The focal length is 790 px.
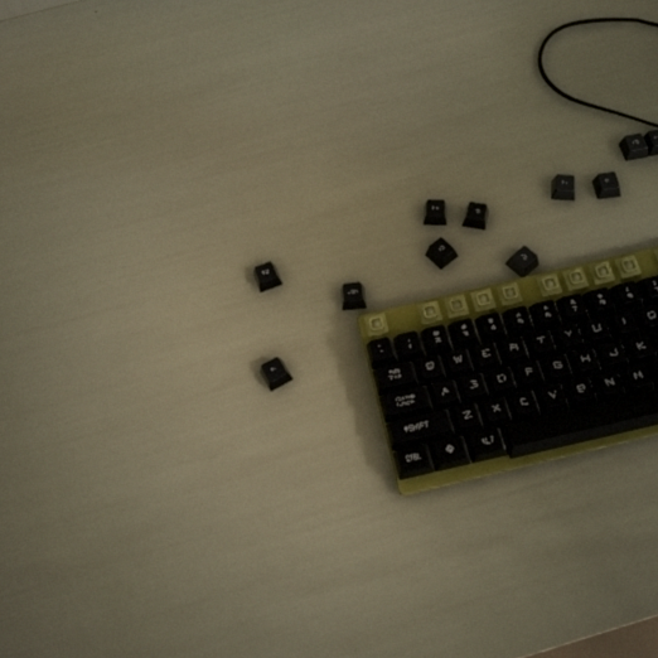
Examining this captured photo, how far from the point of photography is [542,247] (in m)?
0.575

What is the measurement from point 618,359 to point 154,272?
33.7 cm

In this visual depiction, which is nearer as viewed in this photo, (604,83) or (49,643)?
(49,643)

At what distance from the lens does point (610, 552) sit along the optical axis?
0.477 meters

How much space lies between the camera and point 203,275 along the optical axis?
0.591 metres

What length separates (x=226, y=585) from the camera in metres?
0.489

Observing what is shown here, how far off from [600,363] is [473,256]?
12.2 centimetres

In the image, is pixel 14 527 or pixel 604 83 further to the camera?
pixel 604 83

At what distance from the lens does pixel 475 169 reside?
0.612 metres

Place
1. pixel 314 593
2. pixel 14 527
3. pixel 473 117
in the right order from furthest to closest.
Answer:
pixel 473 117 → pixel 14 527 → pixel 314 593

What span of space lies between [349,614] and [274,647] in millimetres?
48

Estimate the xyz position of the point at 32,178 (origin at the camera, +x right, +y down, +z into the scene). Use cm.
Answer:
(-24.4, -12.4, 64.8)

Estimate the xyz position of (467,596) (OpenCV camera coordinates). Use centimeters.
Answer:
(8.3, 16.0, 47.3)

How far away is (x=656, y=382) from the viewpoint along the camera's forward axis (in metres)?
0.505

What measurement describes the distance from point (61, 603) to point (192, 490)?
103 millimetres

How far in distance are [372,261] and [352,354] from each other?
0.253 feet

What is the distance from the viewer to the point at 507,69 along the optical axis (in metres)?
0.655

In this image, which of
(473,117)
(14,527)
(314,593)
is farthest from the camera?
(473,117)

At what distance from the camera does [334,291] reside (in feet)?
1.885

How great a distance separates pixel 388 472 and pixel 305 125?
30.0 centimetres

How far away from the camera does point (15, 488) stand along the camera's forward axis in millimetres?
530

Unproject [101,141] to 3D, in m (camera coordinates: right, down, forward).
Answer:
(-0.191, -0.157, 0.659)
